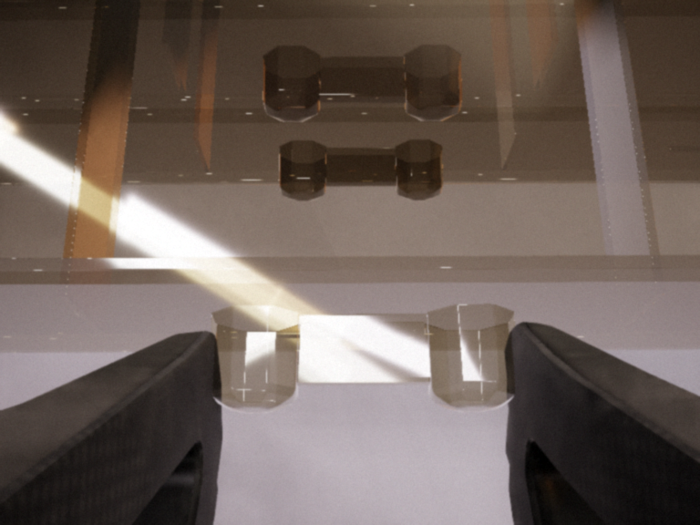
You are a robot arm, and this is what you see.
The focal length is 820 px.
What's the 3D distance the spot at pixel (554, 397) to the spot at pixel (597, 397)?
Best guess: 0.4 inches.

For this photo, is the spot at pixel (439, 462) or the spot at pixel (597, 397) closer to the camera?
The spot at pixel (597, 397) is in front.

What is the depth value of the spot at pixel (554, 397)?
The camera is 3.0 inches from the spot at pixel (554, 397).

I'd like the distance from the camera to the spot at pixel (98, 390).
It's about 2.6 inches away.

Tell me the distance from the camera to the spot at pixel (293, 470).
It's about 6.9 inches away.

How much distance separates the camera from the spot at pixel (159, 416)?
That's 2.7 inches.

